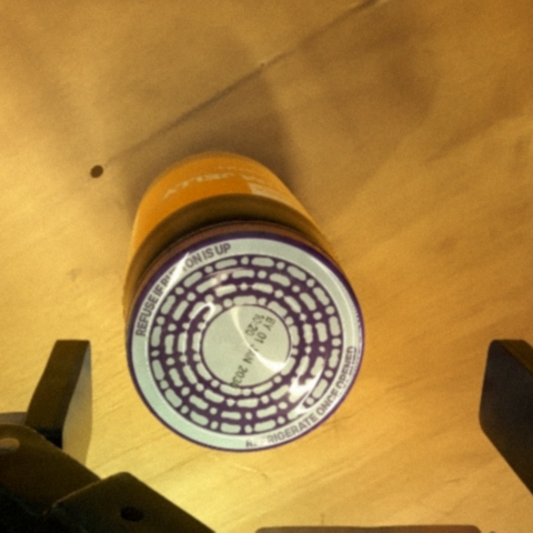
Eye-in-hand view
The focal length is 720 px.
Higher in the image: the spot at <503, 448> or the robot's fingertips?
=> The robot's fingertips.
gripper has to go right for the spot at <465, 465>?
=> Yes.
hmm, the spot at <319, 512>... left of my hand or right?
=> Right.
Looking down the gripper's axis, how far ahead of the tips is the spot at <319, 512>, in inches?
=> 6.2 inches.
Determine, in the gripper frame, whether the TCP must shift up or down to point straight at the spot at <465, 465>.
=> Down.
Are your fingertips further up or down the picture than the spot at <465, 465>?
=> Up.
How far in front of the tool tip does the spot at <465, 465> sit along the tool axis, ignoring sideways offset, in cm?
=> 15.7 centimetres.
